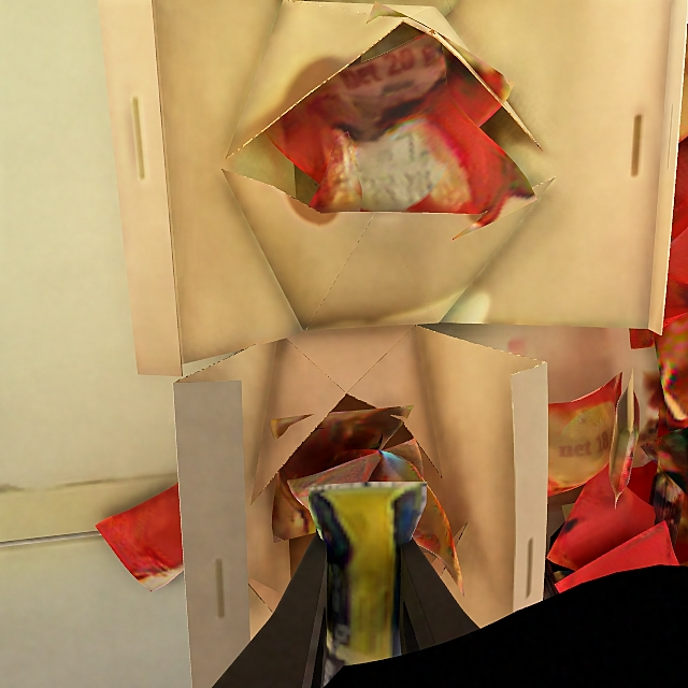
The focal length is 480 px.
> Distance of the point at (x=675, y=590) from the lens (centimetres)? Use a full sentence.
The distance from the camera to the point at (x=675, y=590) is 1.4cm.
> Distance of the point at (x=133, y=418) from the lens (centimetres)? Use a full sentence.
The distance from the camera to the point at (x=133, y=418) is 20.3cm.
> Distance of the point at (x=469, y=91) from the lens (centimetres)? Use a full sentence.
The distance from the camera to the point at (x=469, y=91) is 16.5cm.
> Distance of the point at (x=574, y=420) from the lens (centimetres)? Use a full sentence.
The distance from the camera to the point at (x=574, y=420) is 21.1cm.
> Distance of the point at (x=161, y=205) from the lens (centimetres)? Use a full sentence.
The distance from the camera to the point at (x=161, y=205) is 12.5cm.
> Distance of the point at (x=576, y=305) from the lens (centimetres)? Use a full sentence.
The distance from the camera to the point at (x=576, y=305) is 18.6cm.
